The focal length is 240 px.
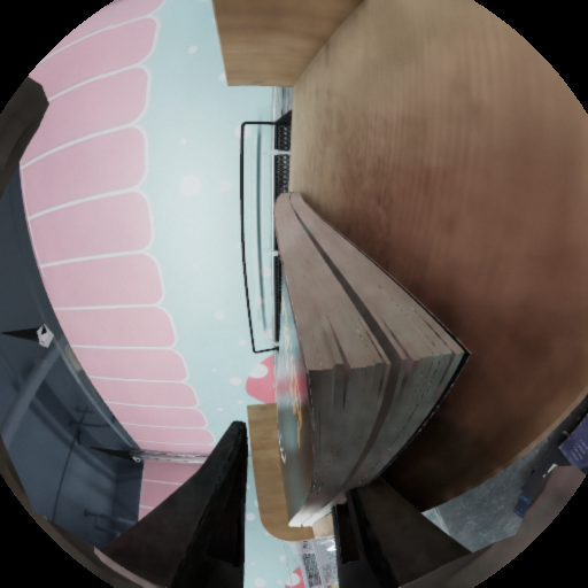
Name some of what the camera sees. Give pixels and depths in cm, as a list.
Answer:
- black wire basket [285, 122]: 23.9 cm
- book [363, 401]: 2.4 cm

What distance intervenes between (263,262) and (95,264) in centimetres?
31.6

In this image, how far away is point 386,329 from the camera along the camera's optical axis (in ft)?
0.08

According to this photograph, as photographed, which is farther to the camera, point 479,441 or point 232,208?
point 232,208

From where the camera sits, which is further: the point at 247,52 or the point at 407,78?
the point at 247,52

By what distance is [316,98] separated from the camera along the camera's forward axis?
9.5 centimetres

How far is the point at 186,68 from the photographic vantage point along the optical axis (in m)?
0.20

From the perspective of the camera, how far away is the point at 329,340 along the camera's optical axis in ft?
0.08

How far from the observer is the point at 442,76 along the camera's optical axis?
26mm

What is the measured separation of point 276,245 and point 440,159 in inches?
11.59

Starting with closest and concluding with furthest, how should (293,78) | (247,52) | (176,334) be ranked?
(247,52), (293,78), (176,334)

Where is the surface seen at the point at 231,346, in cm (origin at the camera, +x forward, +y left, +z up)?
(45.6, 12.5, -10.5)

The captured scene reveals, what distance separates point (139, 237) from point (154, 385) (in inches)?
14.33

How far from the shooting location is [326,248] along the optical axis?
0.05 metres

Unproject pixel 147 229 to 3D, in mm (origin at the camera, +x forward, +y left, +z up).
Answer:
(319, 234, 104)

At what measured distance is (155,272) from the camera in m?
0.36

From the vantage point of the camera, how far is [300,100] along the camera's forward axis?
12.3 centimetres

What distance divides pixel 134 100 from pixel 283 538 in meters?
0.59
